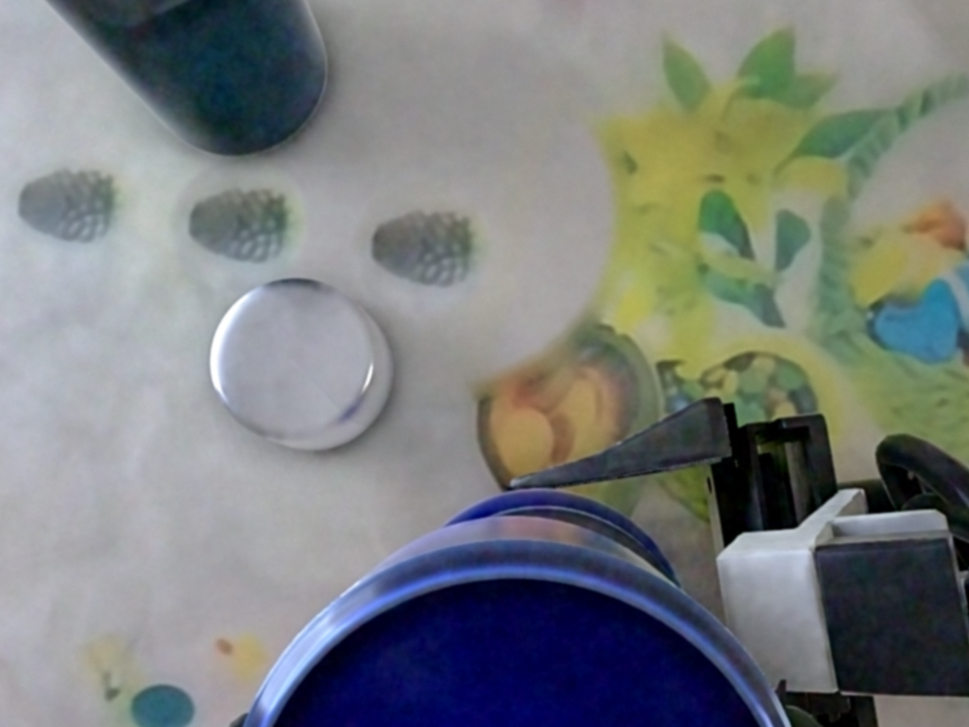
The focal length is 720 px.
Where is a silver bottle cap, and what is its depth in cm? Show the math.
Position in the image: (323, 384)
Endpoints: (236, 302), (364, 430)
Span in the image = √((364 − 236)² + (430 − 302)²) = 181 px
True span ≈ 7.4 cm
Depth = focal length × true span ÷ span in the image = 720 × 7.4 ÷ 181 = 29.4 cm
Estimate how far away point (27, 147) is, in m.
0.342
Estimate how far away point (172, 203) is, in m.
0.336
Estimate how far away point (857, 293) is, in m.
0.318
